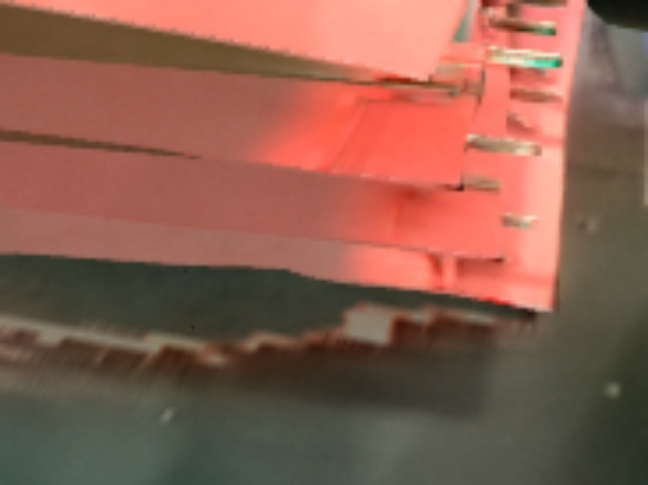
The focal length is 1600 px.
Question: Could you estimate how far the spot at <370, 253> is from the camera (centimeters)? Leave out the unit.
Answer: 60.6

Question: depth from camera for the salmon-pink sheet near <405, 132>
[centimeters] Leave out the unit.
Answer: 55.7

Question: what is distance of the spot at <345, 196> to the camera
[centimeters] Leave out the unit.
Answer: 58.5

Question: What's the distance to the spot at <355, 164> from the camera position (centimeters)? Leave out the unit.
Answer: 54.6

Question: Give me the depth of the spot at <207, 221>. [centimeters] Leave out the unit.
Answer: 57.5

